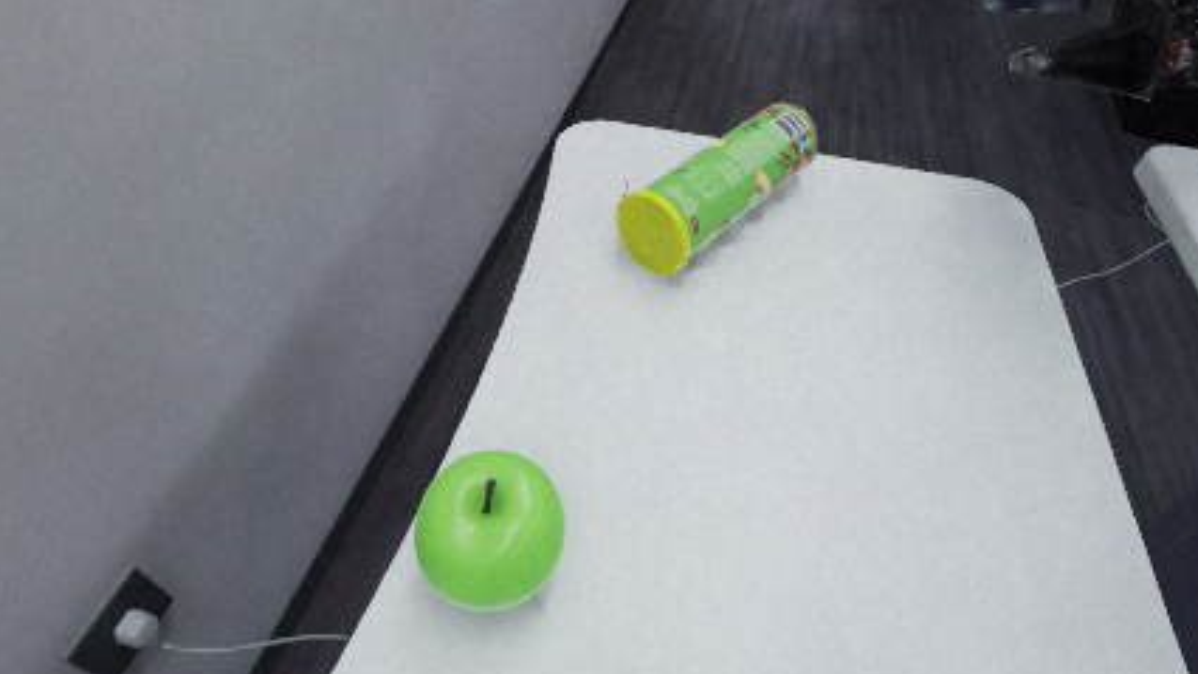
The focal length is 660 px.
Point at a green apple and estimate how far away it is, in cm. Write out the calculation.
Location: (491, 528)
Edges: (490, 449), (490, 608)
Size in the image = 608 − 449 = 159 px
Actual size ≈ 7.8 cm
Depth = focal length × actual size ÷ size in the image = 660 × 7.8 ÷ 159 = 32.4 cm
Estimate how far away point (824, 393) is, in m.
0.477
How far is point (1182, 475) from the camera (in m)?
1.220
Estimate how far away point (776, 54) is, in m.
2.248
